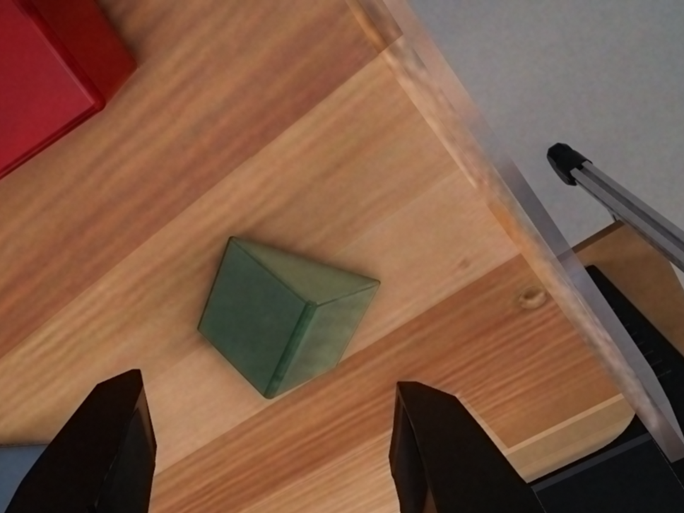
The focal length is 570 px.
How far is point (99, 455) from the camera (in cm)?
9.6
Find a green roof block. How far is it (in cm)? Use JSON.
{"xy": [273, 307], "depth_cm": 12.7}
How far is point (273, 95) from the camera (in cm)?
11.7
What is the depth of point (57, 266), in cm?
13.7
